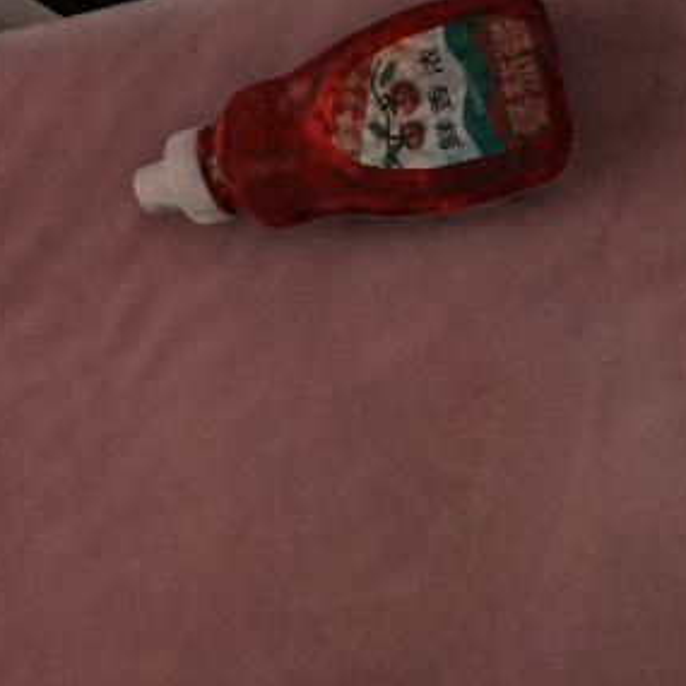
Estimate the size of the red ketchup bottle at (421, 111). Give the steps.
Actual span ≈ 14.1 cm
Endpoints: (199, 167), (562, 76)
Span in the image = √((562 − 199)² + (167 − 76)²) = 374 px
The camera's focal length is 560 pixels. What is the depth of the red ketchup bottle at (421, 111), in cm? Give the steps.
Distance = focal length × actual span / span in the image = 560 × 14.1 / 374 = 21.1 cm
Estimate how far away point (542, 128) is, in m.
0.202
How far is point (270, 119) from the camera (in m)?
0.213
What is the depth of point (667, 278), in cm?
23.9
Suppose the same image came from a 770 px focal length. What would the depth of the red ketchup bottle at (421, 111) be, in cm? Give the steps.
Distance = focal length × actual span / span in the image = 770 × 14.1 / 374 = 29.0 cm
